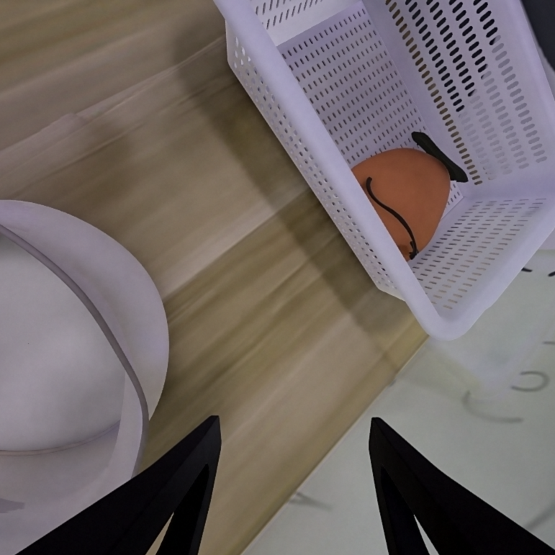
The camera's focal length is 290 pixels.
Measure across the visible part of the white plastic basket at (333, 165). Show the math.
True size ≈ 25.2 cm
Opposite edges: (309, 186), (532, 37)
Apparent size = √((532 - 309)² + (186 - 37)²) = 268 px
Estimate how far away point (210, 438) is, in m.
0.09
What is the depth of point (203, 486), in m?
0.09
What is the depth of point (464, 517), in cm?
5.4
